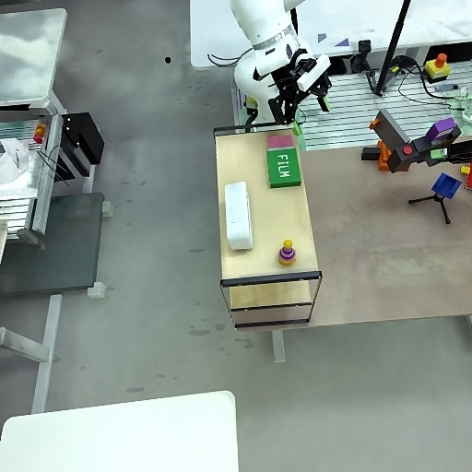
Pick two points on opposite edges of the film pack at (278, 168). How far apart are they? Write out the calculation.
Real size ≈ 6.9 cm
Endpoints: (268, 170), (298, 166)
Size in pixels = √((298 - 268)² + (170 - 166)²) = 30 px
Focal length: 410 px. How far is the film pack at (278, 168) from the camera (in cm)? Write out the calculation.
Distance = focal length × real size / size in pixels = 410 × 6.9 / 30 = 94.3 cm
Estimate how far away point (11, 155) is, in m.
1.520
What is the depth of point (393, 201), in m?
1.272
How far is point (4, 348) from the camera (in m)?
1.642
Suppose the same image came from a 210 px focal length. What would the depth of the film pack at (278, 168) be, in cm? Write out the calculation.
Distance = focal length × real size / size in pixels = 210 × 6.9 / 30 = 48.3 cm
